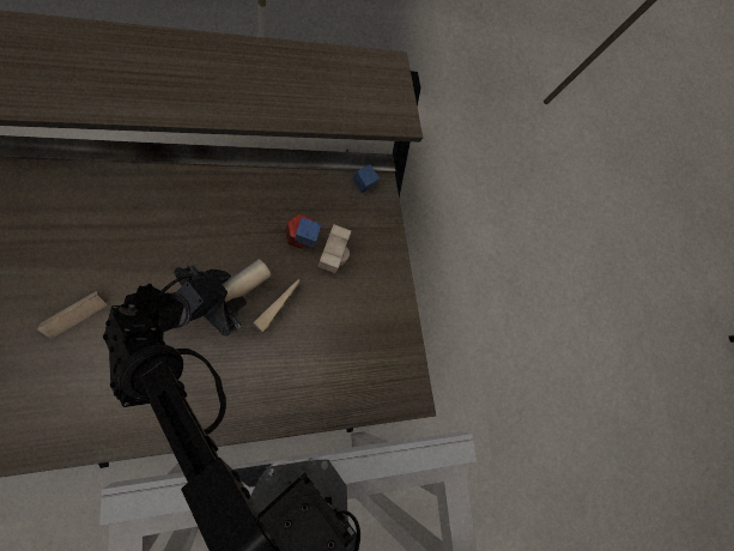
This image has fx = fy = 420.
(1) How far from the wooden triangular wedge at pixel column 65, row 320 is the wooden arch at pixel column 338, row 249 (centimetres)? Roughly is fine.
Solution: 37
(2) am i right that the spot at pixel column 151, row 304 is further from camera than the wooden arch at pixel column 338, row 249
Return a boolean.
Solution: false
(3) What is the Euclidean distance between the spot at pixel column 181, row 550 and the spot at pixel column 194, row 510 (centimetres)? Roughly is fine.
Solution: 80
